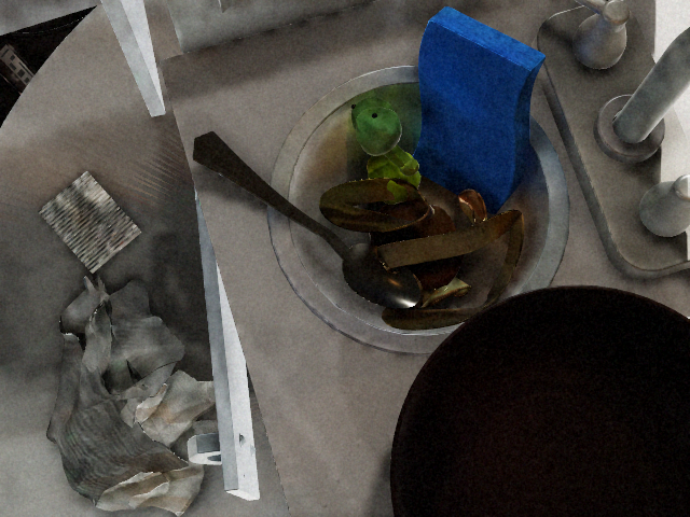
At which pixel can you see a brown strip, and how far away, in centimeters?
(394, 252), 61.7 centimeters

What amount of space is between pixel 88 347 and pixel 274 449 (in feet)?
1.474

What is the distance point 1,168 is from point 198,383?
30.5 cm

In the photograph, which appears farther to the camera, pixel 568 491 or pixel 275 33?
pixel 275 33

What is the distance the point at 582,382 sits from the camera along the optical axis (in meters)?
0.550

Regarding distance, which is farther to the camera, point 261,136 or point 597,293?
point 261,136

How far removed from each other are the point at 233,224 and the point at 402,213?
10.3 cm

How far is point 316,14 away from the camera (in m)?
0.631

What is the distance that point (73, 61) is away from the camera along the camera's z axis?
3.636ft

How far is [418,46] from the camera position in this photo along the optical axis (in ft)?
2.061

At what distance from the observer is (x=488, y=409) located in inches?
21.54

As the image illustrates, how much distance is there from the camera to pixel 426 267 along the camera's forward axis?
0.634m

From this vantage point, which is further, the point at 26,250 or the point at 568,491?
the point at 26,250

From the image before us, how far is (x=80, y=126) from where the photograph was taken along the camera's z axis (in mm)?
1092

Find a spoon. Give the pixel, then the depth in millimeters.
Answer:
(362, 281), 616 millimeters

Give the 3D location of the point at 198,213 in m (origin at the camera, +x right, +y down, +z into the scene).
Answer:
(-0.092, -0.028, 0.700)

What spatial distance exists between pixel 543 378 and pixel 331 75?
20.7 cm

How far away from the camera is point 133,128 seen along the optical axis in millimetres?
1091

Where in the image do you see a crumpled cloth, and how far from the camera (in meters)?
(154, 414), 0.952 meters

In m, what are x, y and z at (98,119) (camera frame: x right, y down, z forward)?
(-0.243, -0.138, 1.094)
